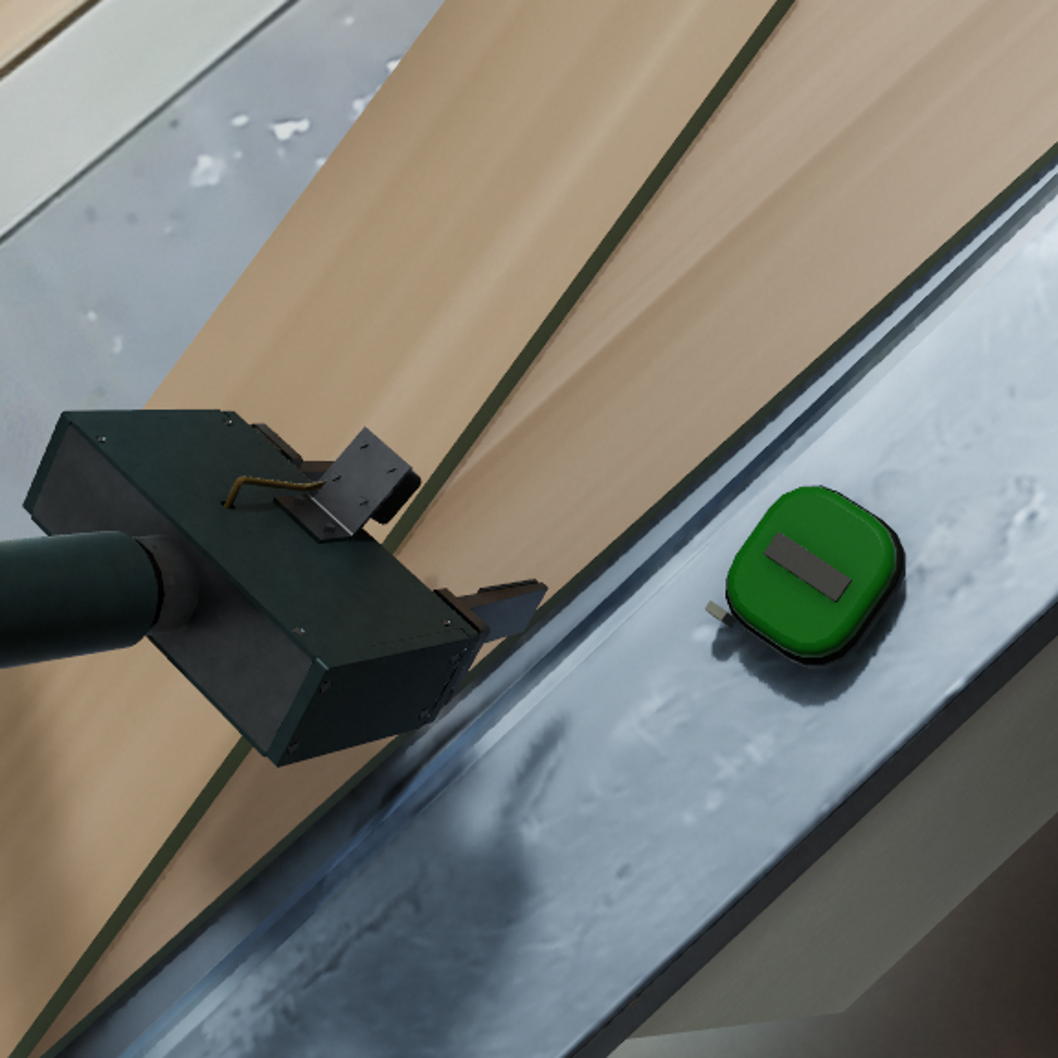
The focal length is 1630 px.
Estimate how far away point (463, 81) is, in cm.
83.3
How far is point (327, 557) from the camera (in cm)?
59.7
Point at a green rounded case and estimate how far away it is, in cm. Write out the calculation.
Position in the image: (838, 555)
Edges: (769, 644), (861, 506)
Span in pixels = √((861 - 769)² + (644 - 506)²) = 166 px
Real span ≈ 7.2 cm
Distance from the camera = focal length × real span / span in pixels = 1630 × 7.2 / 166 = 70.7 cm
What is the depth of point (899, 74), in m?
0.786
